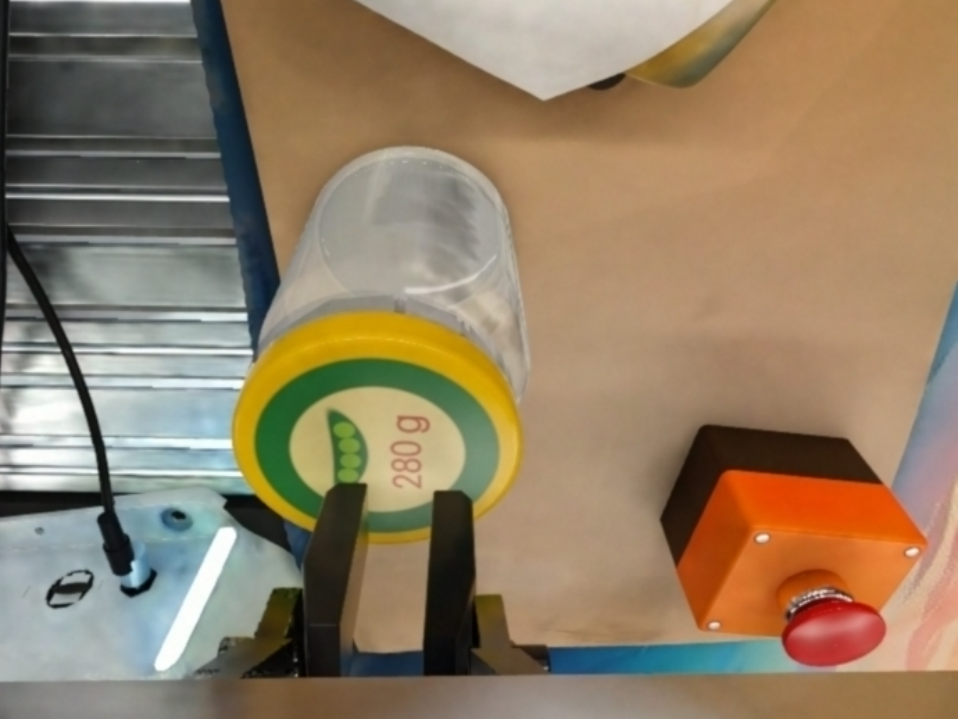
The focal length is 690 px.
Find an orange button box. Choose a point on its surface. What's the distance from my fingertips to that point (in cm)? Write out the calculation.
Where the fingertips would meet: pixel (396, 516), depth ≈ 16.4 cm
Orange button box: pixel (754, 494), depth ≈ 29.1 cm
Ahead = object depth - fingertip depth = 29.1 - 16.4 = 12.7 cm
Right of the fingertips ≈ 14.6 cm
Down from the fingertips ≈ 3.5 cm
Straight-line distance = √(ahead² + right² + down²) = √(12.7² + 14.6² + 3.5²) = 19.7 cm
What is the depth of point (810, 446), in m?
0.32
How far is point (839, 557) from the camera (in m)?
0.28
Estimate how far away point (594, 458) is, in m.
0.34
